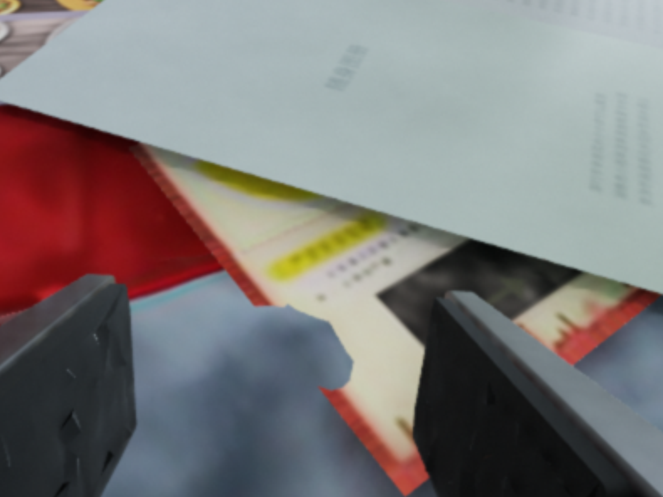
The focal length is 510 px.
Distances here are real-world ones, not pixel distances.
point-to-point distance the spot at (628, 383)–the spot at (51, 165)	16.3 centimeters.
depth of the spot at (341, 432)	10.5 centimeters.
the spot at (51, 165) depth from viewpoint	14.5 centimeters.
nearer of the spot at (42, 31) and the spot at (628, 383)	The spot at (628, 383).
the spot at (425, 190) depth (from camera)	14.2 centimeters.
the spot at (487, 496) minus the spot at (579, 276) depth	-8.9 centimeters.
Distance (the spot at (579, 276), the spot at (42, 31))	19.4 centimeters.
